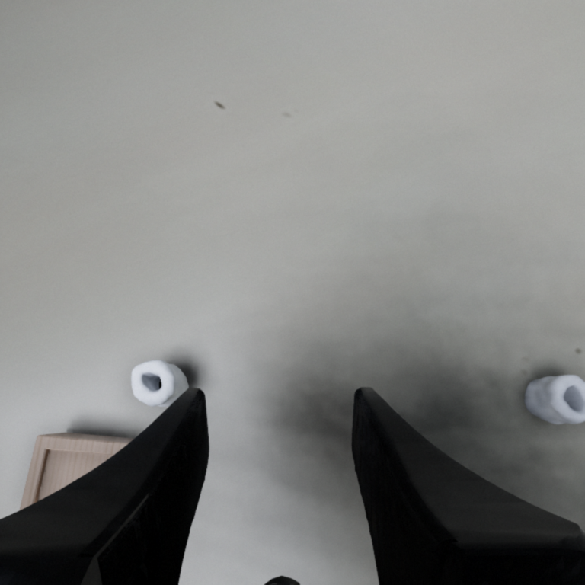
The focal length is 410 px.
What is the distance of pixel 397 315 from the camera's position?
19.6cm

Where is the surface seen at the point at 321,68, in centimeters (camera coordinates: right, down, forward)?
(1.7, -12.7, 23.5)

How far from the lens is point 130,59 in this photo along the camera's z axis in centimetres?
23.8

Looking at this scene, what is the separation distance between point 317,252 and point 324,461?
0.318 ft

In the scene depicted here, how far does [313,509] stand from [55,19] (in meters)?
0.304

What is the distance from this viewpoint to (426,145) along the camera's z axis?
0.221 meters

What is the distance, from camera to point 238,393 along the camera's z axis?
187 millimetres

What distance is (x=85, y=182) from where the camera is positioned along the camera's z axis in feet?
0.711

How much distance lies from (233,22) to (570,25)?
7.80 inches

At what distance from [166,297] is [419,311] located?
12.1cm

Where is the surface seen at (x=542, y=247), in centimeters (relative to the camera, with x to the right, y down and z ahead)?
(12.4, -2.2, 20.4)

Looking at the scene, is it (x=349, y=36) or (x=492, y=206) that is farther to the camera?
(x=349, y=36)

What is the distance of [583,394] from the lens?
0.163 meters

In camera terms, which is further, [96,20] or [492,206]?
[96,20]

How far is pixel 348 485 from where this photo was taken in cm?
17.6

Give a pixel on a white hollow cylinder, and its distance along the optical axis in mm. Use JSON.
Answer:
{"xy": [160, 370], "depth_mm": 165}

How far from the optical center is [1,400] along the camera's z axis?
0.614ft

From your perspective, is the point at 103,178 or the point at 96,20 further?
the point at 96,20
